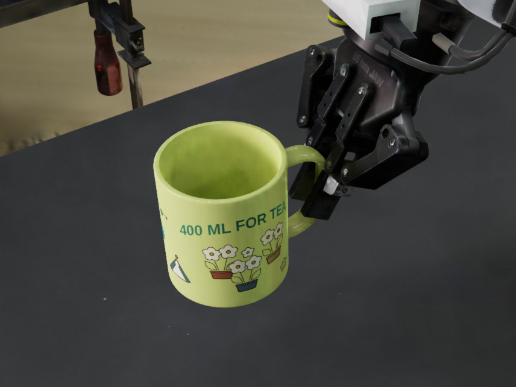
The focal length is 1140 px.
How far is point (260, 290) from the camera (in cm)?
76.3
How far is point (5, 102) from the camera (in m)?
2.295
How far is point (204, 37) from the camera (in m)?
2.476
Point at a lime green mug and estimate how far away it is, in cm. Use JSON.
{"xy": [218, 202], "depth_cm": 70.3}
